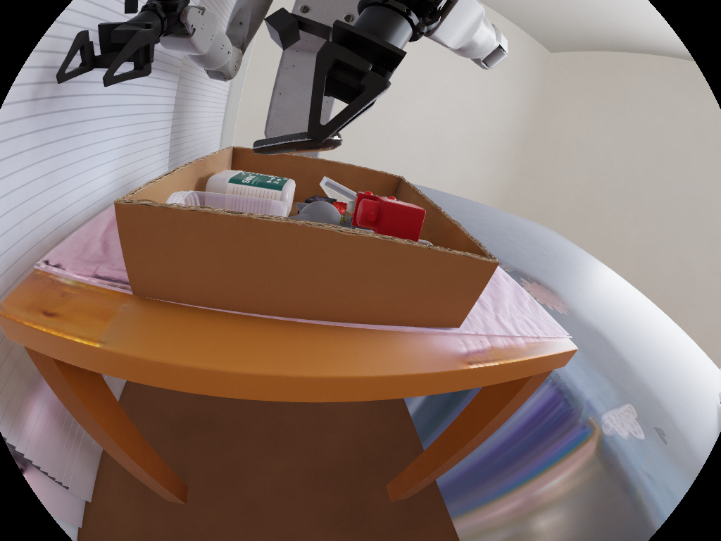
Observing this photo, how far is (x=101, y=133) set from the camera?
0.316m

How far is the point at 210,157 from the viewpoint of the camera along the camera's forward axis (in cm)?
24.2

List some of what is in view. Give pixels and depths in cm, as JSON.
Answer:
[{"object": "red toy train car", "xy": [387, 214], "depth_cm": 19.6}]

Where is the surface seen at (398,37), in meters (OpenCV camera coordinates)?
(0.035, -0.217, 0.187)

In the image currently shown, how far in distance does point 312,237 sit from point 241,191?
133mm

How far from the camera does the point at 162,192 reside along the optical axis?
15.9cm

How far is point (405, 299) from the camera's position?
0.179 m

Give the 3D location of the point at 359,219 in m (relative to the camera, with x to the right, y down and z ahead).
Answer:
(-0.001, -0.038, 0.203)

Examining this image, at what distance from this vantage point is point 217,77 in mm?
587

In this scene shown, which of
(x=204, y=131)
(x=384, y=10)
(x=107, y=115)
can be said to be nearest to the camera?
(x=384, y=10)

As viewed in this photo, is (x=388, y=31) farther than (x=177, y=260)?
Yes

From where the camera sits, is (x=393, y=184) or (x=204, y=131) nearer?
(x=393, y=184)

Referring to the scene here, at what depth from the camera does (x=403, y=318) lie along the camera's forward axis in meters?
0.189

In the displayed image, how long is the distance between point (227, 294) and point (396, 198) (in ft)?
0.931

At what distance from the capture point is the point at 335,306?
17.1cm

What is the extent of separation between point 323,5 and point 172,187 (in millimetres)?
683

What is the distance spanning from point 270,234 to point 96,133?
0.556 meters

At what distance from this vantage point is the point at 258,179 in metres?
0.242
